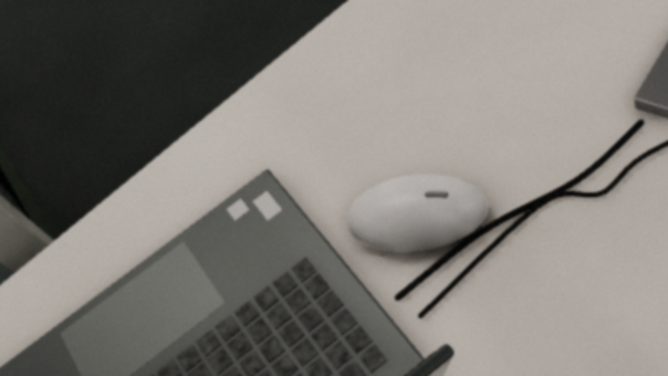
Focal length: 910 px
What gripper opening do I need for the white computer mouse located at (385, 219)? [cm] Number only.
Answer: 5.6
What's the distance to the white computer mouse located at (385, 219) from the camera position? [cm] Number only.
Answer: 66.1
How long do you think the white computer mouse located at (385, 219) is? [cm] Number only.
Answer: 10.5
